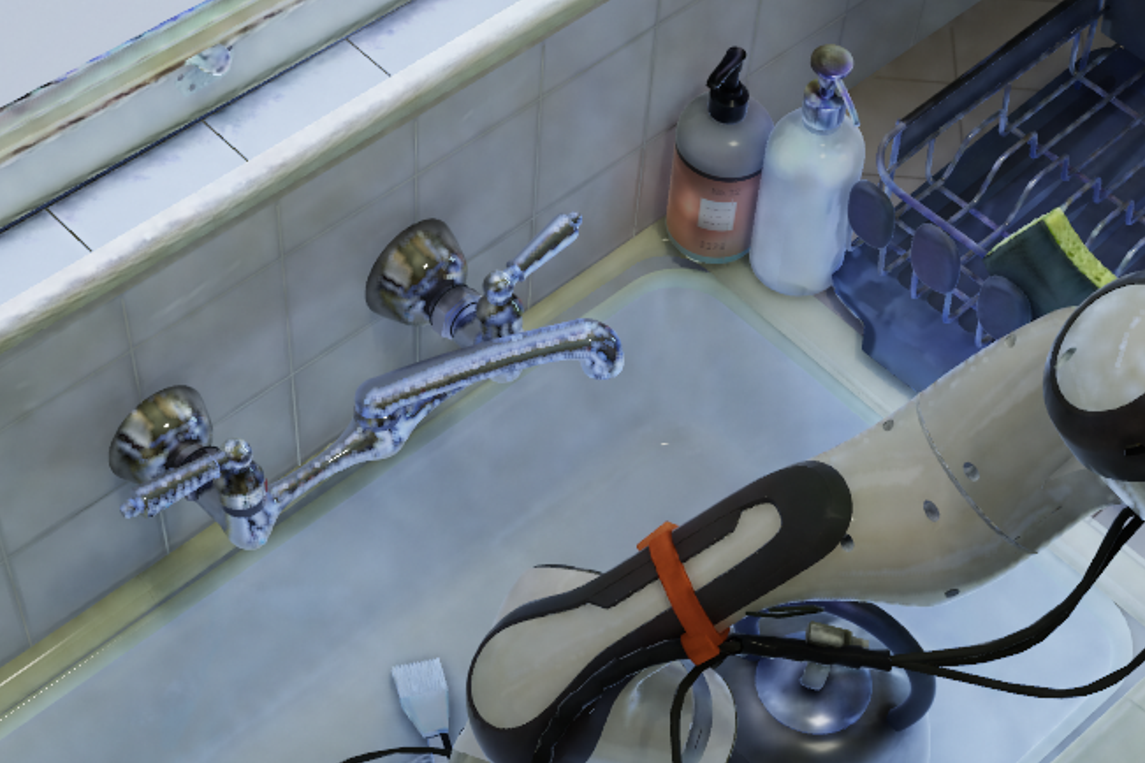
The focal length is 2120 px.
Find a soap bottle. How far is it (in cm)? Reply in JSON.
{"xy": [702, 167], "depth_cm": 150.5}
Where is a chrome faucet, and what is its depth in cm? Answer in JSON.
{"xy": [430, 255], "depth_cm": 136.2}
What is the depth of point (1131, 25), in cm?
165.1
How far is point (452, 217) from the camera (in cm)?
139.5
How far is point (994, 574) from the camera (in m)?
1.158
